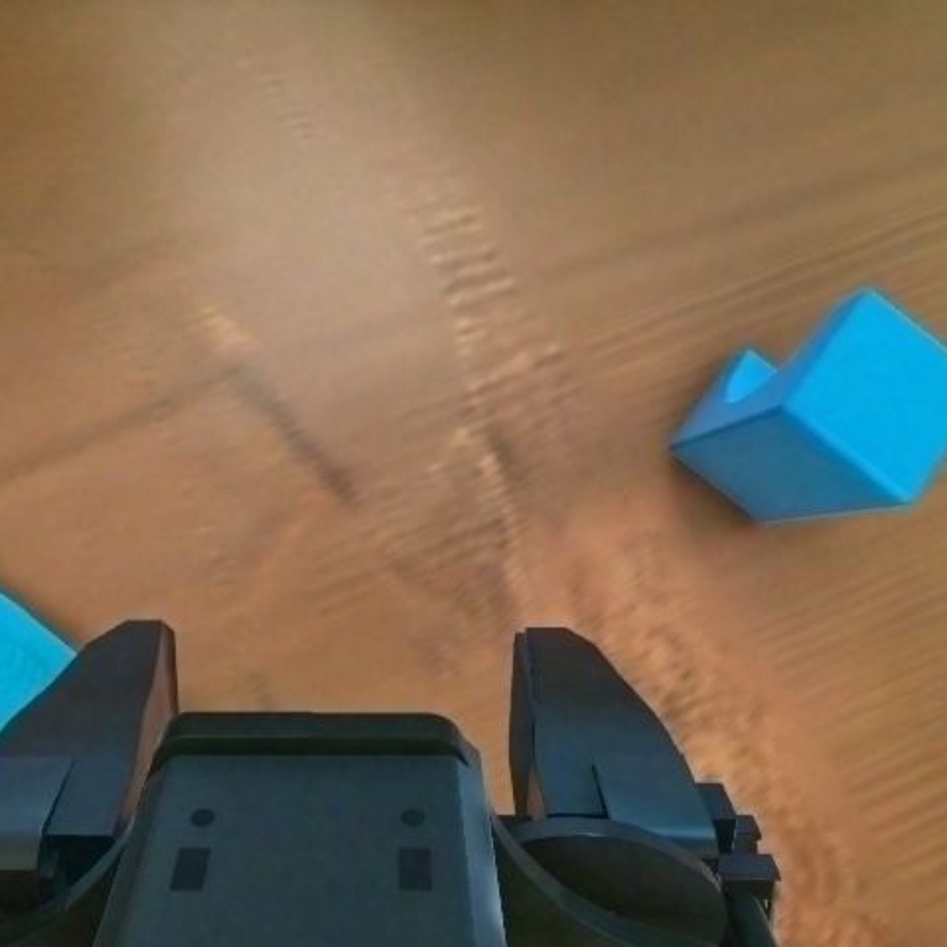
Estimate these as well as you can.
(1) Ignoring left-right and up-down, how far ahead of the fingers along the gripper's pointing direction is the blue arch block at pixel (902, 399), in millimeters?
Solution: I'd say 46 mm.
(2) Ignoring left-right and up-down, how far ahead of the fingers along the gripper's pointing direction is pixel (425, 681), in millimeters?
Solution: I'd say 67 mm.
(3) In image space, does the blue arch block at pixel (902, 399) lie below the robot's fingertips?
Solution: No.
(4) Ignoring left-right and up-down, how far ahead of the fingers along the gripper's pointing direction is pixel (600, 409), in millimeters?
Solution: I'd say 101 mm.
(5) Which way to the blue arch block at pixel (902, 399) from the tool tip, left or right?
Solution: The blue arch block at pixel (902, 399)? right.
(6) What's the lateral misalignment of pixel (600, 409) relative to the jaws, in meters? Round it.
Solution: Approximately 0.06 m to the right.
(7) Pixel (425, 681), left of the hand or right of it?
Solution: Going by the photo, right.
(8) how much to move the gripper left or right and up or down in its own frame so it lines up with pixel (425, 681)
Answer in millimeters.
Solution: Shift 16 mm to the right and 46 mm down.
